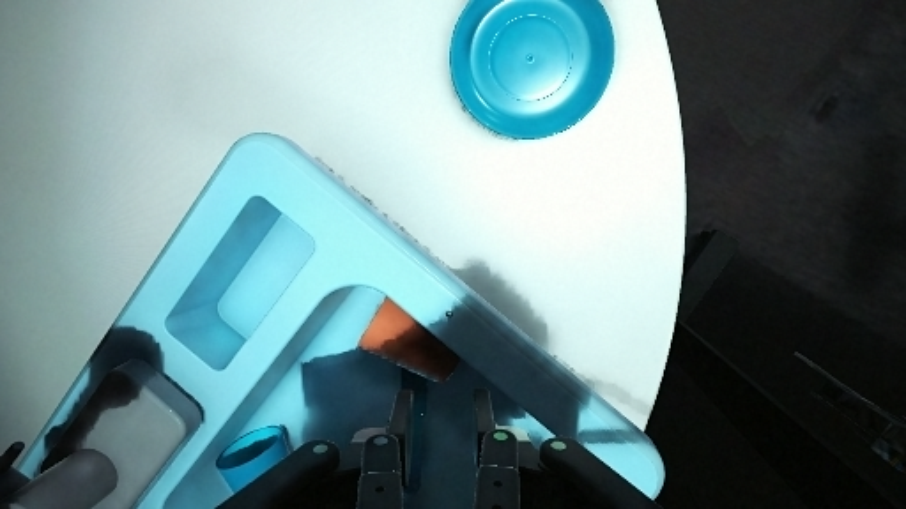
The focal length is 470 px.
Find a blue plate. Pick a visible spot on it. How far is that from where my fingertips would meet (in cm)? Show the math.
Where the fingertips would meet: pixel (444, 411), depth ≈ 20.3 cm
Blue plate: pixel (563, 43), depth ≈ 28.5 cm
Ahead = object depth - fingertip depth = 28.5 - 20.3 = 8.2 cm
Right of the fingertips ≈ 7.1 cm
Down from the fingertips ≈ -19.8 cm
Straight-line distance = √(ahead² + right² + down²) = √(8.2² + 7.1² + (-19.8)²) = 22.6 cm
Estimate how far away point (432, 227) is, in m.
0.32
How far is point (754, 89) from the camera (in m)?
1.23
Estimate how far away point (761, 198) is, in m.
1.27
